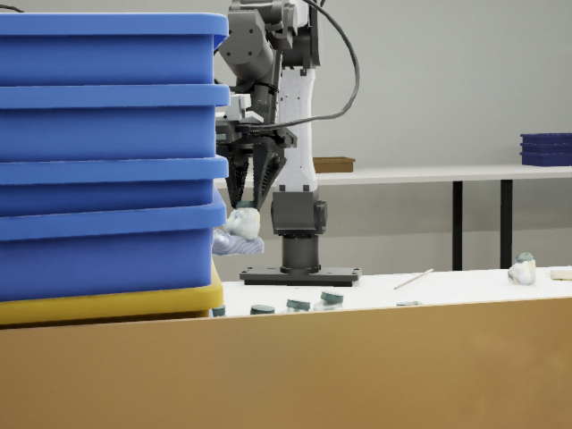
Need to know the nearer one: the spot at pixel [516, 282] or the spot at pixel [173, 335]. the spot at pixel [173, 335]
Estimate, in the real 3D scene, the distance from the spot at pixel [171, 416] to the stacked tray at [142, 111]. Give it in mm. 206 mm
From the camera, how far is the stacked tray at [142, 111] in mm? 599 mm
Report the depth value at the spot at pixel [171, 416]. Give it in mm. 593 mm
